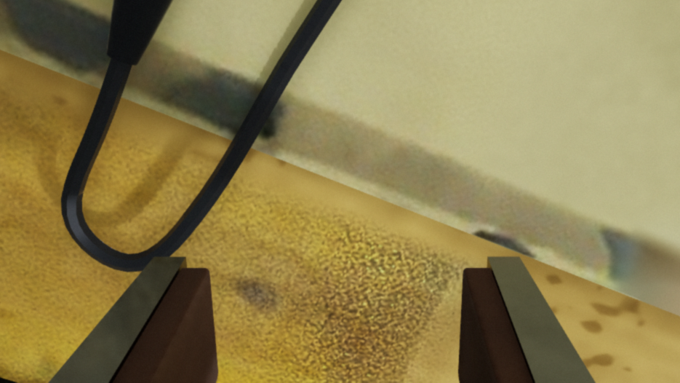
fingers -> the black multimeter probe at (136,30): lateral, vertical, depth?
Options: left by 1.3 inches, up by 1.2 inches, forward by 1.5 inches | left by 1.3 inches, down by 1.2 inches, forward by 1.5 inches | right by 1.3 inches, up by 1.2 inches, forward by 1.5 inches | right by 1.3 inches, down by 1.2 inches, forward by 1.5 inches
left by 1.3 inches, up by 1.2 inches, forward by 1.5 inches
Is the surface at (406,1) located at the right of the gripper, in this picture?
Options: No | Yes
Yes
Work out how far left or right the surface at (652,272) is from the claw.
Options: left by 2.4 inches | right by 2.4 inches
right by 2.4 inches
To point the jaws dead-on at the surface at (335,111), how much should they move horizontally and vertically in the tool frame?
left by 0.1 inches, up by 0.6 inches
End effector frame, image vertical: up or down toward the surface at (406,1)?
Options: up | down
up
